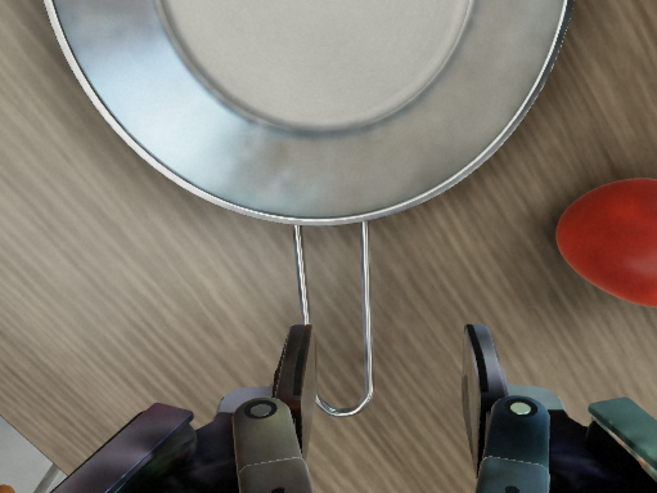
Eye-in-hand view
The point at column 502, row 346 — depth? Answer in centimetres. 23.7
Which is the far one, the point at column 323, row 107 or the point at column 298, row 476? point at column 323, row 107
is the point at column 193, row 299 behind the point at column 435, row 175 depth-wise Yes.
